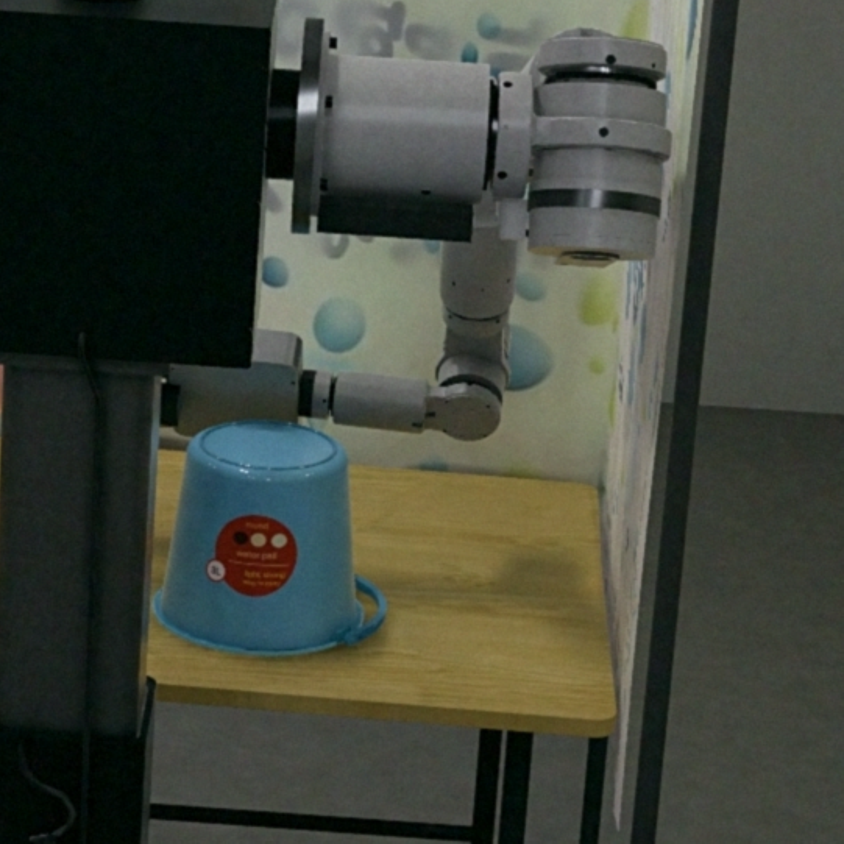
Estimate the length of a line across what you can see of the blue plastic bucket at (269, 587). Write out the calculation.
True size ≈ 23.2 cm
Edge pixels: (269, 421), (269, 655)
Size in pixels = 655 - 421 = 234 px
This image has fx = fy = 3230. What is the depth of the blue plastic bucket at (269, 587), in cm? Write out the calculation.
Distance = focal length * true size / size in pixels = 3230 * 23.2 / 234 = 320.2 cm
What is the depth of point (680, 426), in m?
2.73
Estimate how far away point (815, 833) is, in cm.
435.3
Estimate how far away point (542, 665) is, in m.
3.02
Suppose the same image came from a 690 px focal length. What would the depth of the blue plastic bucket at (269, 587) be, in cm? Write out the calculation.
Distance = focal length * true size / size in pixels = 690 * 23.2 / 234 = 68.4 cm
